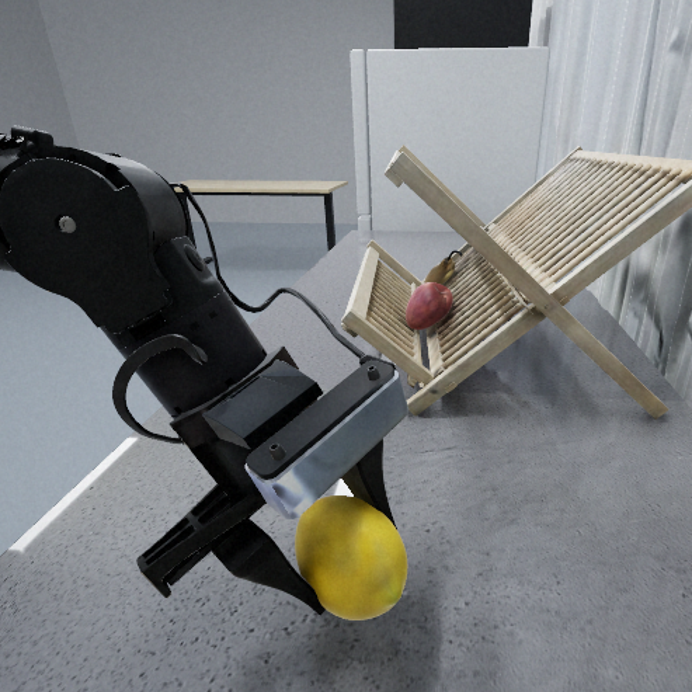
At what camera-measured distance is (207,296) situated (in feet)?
0.764

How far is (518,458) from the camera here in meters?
0.451

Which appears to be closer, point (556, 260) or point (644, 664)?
point (644, 664)

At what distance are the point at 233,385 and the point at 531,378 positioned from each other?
0.476m

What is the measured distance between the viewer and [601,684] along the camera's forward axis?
25.0 centimetres

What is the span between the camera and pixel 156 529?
0.408 metres

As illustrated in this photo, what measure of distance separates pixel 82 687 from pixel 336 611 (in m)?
0.160

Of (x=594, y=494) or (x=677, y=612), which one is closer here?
(x=677, y=612)

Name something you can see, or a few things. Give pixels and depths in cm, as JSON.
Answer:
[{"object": "apple", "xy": [424, 298], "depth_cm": 62.8}, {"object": "dish rack", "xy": [386, 296], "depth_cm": 70.7}, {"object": "yellow lemon", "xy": [355, 581], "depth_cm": 25.1}]

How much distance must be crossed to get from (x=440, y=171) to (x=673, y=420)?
1246 mm

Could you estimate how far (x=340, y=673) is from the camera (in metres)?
0.277

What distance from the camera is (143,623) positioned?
326mm

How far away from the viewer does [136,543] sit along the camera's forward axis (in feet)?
1.297

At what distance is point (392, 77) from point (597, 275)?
4.179 feet

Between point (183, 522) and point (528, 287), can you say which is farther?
point (528, 287)

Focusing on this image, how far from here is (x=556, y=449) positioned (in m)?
0.458

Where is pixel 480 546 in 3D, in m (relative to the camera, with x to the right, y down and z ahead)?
(0.108, 0.159, 0.354)

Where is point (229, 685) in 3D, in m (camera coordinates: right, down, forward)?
(-0.066, 0.201, 0.280)
